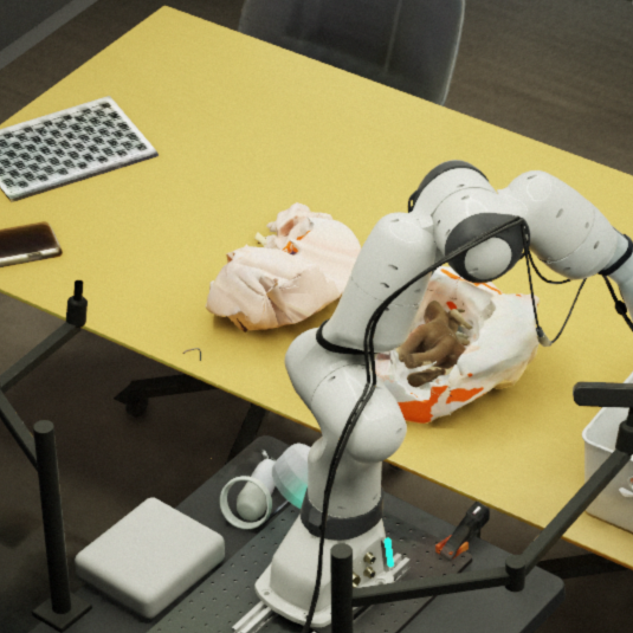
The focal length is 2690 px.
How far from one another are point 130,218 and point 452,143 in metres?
0.64

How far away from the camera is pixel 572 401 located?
4459 mm

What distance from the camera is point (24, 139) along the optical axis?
5.08 meters

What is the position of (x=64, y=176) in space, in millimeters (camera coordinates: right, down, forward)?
(-467, -259, 4979)

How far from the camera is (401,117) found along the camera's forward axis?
5.13 m

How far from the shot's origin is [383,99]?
5.17 metres

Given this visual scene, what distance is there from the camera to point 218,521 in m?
4.28

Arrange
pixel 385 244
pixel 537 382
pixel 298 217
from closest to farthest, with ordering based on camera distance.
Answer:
pixel 385 244, pixel 537 382, pixel 298 217

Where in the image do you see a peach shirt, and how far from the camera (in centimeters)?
[320,253], 469.2 centimeters

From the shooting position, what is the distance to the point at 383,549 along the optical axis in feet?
13.65

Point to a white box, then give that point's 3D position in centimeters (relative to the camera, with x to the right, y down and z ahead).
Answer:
(157, 546), at (-24.5, 35.5, 415.3)

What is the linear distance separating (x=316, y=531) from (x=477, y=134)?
128.5 cm

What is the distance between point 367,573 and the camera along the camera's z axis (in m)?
4.07

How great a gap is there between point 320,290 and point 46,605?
2.619 ft

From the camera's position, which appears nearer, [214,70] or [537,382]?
[537,382]

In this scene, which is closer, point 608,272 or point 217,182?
point 608,272

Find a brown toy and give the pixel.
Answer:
(425,346)

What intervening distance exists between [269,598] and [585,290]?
95.3cm

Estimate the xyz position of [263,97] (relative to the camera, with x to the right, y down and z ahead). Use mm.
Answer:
(-103, -422, 5187)

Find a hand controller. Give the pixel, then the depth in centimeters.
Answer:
(250, 496), 426.4 centimeters

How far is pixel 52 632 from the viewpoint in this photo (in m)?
4.09
